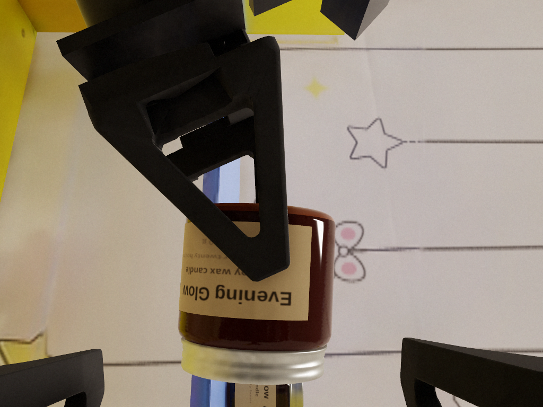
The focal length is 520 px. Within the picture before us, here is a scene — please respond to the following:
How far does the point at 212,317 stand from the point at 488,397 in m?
0.108

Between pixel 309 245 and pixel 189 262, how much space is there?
1.85 inches

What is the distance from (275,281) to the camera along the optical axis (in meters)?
0.187

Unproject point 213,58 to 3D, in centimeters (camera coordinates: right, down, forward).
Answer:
(-1.9, -4.8, 17.3)

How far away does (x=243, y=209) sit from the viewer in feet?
0.625

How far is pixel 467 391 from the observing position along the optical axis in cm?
10.8

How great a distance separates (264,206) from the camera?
18.2cm

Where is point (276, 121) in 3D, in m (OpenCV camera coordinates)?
(0.002, -0.028, 0.178)

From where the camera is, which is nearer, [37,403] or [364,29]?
[37,403]

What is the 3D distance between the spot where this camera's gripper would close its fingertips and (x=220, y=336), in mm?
32

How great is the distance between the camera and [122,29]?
17.6cm

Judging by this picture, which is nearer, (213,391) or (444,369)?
(444,369)

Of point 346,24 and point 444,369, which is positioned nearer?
point 444,369

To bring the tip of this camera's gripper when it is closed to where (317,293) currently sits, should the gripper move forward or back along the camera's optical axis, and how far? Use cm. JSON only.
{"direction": "forward", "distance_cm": 3.9}

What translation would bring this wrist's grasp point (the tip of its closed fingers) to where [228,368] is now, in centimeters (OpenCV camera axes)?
(-1.0, 1.0, 2.9)

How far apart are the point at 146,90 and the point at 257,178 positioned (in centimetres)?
4.7

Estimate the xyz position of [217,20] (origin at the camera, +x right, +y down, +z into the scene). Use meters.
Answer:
(-0.021, -0.069, 0.198)

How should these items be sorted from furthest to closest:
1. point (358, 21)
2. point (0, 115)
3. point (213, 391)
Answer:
point (0, 115) → point (213, 391) → point (358, 21)

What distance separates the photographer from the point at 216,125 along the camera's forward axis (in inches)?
10.21

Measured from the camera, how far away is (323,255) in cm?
20.0

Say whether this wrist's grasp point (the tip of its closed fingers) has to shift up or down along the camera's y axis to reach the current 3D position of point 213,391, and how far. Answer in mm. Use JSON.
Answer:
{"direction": "down", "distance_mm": 78}

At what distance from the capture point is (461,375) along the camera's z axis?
0.366ft

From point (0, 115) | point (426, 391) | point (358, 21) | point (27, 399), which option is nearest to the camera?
point (27, 399)

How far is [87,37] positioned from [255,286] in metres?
0.103

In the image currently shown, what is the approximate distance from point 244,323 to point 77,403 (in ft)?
0.202

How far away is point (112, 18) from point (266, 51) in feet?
0.176

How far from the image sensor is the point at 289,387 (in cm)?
43.7
